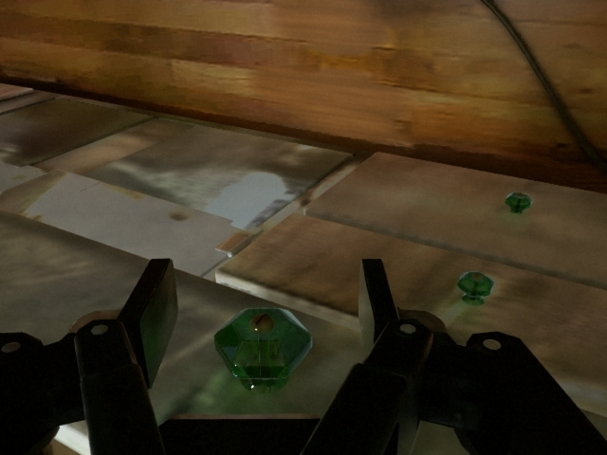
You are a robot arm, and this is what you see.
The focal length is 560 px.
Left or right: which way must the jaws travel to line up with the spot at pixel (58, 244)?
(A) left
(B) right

A

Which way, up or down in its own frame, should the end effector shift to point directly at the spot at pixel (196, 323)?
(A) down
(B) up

A

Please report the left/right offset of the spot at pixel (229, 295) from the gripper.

Left: 19 mm.

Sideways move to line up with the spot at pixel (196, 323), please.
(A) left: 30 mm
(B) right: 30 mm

A

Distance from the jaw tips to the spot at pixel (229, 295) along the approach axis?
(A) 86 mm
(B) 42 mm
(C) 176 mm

B

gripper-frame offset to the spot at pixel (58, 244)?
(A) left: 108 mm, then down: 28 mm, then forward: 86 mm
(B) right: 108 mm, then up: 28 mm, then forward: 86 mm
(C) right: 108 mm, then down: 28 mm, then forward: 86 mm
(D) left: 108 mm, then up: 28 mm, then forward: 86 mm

A

